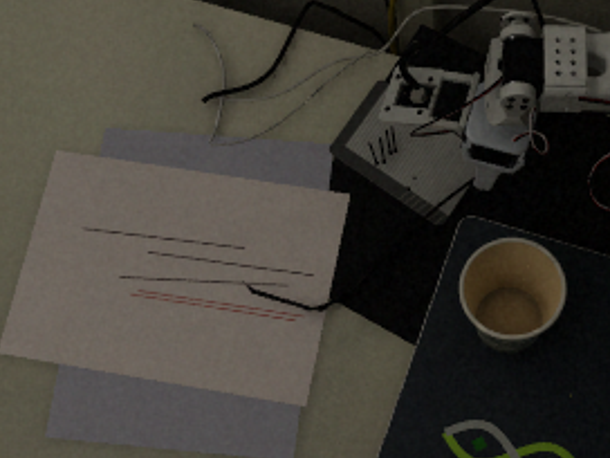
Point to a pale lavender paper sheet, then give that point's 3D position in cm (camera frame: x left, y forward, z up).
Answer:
(104, 414), at (17.2, 95.8, -15.9)

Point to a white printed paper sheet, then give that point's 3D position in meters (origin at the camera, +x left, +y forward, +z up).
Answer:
(182, 268), at (0.108, 0.992, -0.035)

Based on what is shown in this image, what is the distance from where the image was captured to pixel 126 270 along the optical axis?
3.278 ft

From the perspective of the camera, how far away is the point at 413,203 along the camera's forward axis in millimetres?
982

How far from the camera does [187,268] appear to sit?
99.2 centimetres

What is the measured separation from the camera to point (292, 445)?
0.93m

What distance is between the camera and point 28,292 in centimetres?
100.6

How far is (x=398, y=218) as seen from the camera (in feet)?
3.22

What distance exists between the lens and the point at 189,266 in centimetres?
99.2
